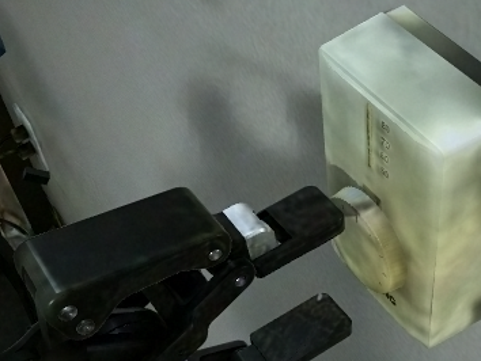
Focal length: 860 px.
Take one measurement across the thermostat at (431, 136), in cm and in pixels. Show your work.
Real span: about 12.7 cm
Opposite edges: (423, 19), (445, 340)
Span in the image = sqrt((445 - 423)^2 + (340 - 19)^2) = 322 px
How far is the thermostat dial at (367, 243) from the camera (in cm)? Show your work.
Real span: about 4.3 cm
Opposite edges: (341, 190), (391, 290)
Span in the image = sqrt((391 - 341)^2 + (290 - 190)^2) = 112 px
Distance = focal length * real span / span in the image = 860 * 4.3 / 112 = 33.0 cm
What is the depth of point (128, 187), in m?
0.989
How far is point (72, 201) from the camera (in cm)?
153.4
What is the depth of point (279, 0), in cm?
40.5
